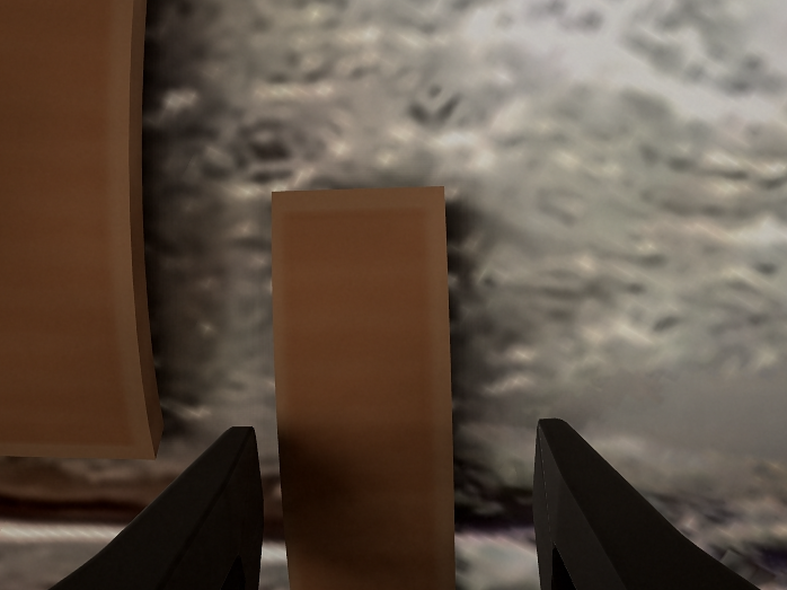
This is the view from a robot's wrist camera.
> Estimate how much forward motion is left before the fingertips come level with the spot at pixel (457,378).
16 mm
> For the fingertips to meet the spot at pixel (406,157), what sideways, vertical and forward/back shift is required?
1 mm right, 29 mm up and 24 mm forward
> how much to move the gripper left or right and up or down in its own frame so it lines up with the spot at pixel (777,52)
48 mm right and 42 mm up
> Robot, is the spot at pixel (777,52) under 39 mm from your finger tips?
No
